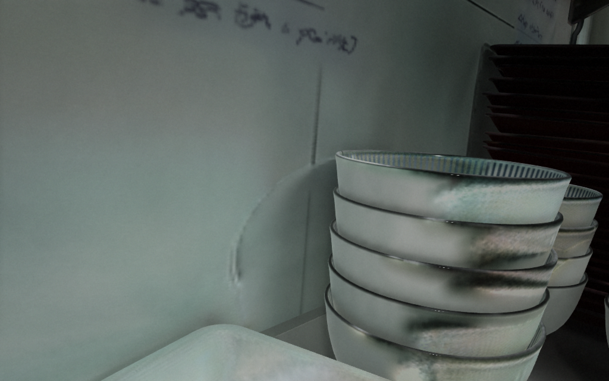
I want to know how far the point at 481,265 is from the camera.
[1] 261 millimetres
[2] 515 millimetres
[1] 261 millimetres
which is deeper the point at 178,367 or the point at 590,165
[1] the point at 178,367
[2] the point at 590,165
[2] the point at 590,165
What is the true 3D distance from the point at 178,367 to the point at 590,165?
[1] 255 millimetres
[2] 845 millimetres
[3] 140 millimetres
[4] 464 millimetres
[4] 464 millimetres
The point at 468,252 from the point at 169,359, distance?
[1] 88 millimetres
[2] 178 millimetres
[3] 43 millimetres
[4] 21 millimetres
[2] 178 millimetres
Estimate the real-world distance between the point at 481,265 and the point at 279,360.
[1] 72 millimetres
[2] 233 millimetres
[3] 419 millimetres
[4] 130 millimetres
[4] 130 millimetres
